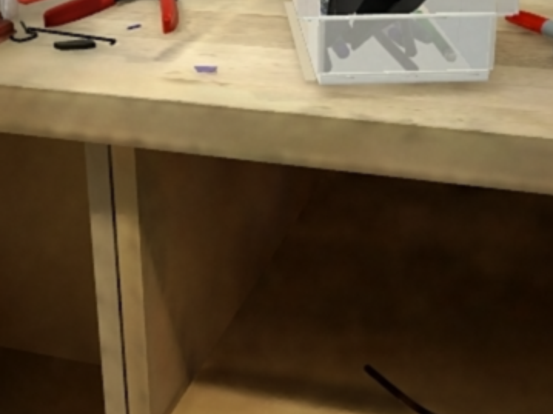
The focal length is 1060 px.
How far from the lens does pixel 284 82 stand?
2.454ft

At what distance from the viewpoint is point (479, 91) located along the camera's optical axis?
28.62 inches

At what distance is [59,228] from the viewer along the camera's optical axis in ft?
5.712

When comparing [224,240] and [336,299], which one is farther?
[336,299]

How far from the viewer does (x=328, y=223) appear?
1.239 metres

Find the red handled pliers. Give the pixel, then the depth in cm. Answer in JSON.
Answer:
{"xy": [168, 0], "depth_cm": 90.1}

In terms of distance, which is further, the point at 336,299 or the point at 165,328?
the point at 336,299

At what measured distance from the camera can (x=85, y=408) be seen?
172.3cm

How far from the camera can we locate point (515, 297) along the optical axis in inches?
42.82

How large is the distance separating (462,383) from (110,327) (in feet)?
1.050

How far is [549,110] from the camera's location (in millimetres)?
693

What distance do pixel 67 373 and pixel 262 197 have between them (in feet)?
2.719

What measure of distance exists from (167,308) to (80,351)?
1000 millimetres

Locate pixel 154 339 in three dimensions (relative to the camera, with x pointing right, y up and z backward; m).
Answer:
(-0.099, -0.108, -0.864)

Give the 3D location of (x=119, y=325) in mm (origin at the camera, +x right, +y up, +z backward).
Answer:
(-126, -95, -848)

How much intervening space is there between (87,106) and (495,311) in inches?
20.00

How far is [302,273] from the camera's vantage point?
3.718ft
